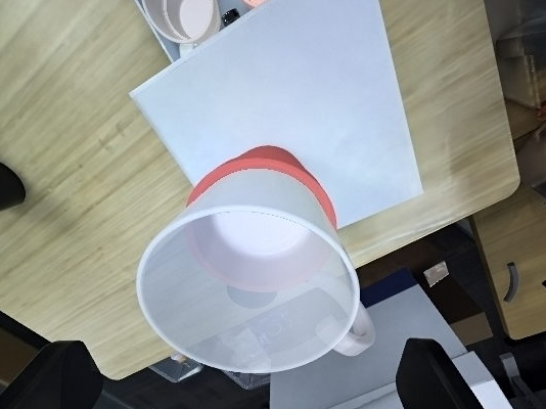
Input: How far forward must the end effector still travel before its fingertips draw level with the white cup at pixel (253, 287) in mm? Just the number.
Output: 47
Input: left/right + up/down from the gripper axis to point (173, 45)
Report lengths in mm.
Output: 109 to the left and 123 up
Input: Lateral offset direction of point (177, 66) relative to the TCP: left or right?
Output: left
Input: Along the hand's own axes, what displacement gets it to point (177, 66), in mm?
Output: 58 to the left, 87 up and 131 forward
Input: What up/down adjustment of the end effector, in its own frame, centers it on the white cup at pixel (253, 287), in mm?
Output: 25 down
